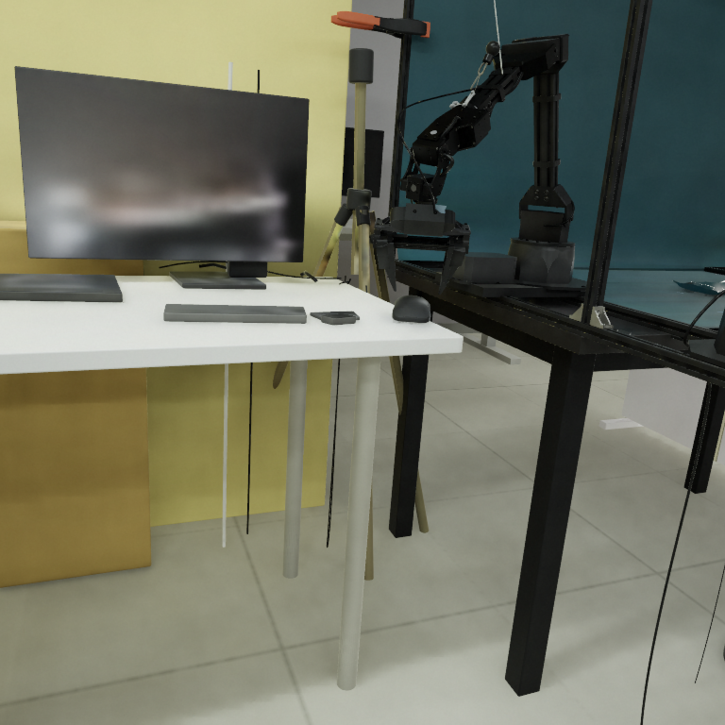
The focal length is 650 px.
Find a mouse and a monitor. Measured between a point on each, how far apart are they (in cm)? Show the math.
Mouse: at (413, 304), depth ≈ 107.7 cm
Monitor: at (99, 170), depth ≈ 118.2 cm
Difference in the image plane ≈ 62.0 cm
Depth difference = 118.2 − 107.7 = 10.5 cm
Total distance = √(difference in the image plane² + depth difference²) = √(62.0² + 10.5²) = 62.9 cm
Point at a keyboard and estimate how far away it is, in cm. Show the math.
Position in the image: (233, 314)
Edges: (163, 312), (306, 315)
Size in the image = √((306 − 163)² + (315 − 312)²) = 143 px
Actual size ≈ 21.4 cm
Depth = focal length × actual size ÷ size in the image = 650 × 21.4 ÷ 143 = 97.3 cm
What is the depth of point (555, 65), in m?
1.115
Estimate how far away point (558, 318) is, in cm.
101.7
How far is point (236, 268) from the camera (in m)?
1.343
